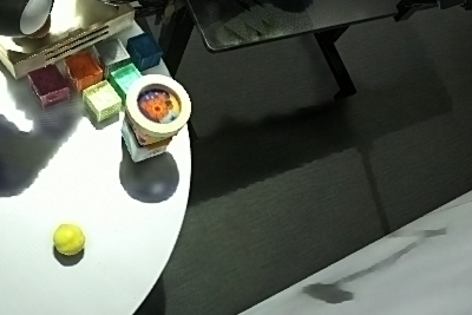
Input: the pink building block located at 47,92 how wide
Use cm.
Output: 6.4 cm
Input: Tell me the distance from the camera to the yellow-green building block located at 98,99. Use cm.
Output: 86.3 cm
